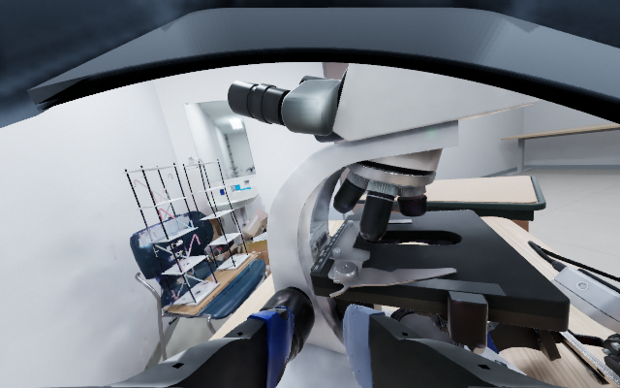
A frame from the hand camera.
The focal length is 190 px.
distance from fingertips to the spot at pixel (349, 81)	146 millimetres
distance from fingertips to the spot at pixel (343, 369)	147 millimetres
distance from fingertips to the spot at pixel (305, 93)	143 millimetres
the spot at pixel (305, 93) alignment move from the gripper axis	left 7 millimetres; up 140 millimetres
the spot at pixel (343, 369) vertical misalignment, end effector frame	down 106 millimetres
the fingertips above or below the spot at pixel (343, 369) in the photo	above
